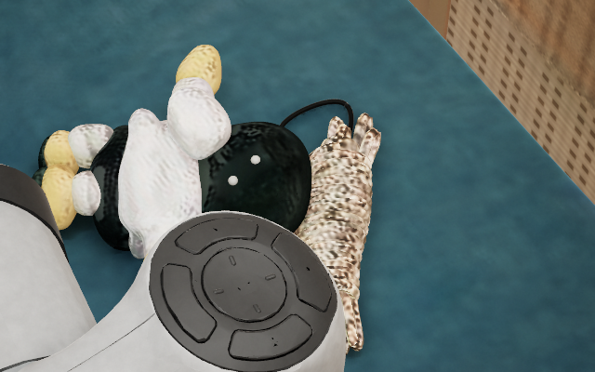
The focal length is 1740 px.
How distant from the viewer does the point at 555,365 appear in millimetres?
1061

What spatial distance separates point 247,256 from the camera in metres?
0.636

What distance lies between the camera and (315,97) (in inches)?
46.35

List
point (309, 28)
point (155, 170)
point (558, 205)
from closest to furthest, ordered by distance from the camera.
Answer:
point (155, 170) → point (558, 205) → point (309, 28)

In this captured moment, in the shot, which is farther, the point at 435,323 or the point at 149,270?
the point at 435,323

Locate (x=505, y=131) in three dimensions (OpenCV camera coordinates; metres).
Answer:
(0.139, -0.036, 1.165)

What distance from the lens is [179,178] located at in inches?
41.39

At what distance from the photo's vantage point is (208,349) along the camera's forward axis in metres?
0.611

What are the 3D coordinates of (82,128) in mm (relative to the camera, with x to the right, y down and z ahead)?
(-135, -36, 1094)

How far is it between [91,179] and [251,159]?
10.0cm

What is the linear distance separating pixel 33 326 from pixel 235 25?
59.1 centimetres

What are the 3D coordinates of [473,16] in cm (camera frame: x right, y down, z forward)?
(18.9, -18.2, 187.4)

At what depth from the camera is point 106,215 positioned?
1.063 meters

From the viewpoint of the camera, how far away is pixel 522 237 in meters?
1.115

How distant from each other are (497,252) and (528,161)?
7.7cm

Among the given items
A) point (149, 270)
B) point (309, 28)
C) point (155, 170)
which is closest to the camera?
point (149, 270)

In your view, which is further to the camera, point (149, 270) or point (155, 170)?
point (155, 170)

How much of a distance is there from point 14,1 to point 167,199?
0.253 m

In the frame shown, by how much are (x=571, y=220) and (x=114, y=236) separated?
29.3 cm

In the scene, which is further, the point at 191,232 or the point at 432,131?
the point at 432,131

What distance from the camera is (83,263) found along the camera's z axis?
1.093 meters

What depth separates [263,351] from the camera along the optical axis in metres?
0.615

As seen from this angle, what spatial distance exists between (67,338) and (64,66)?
21.87 inches
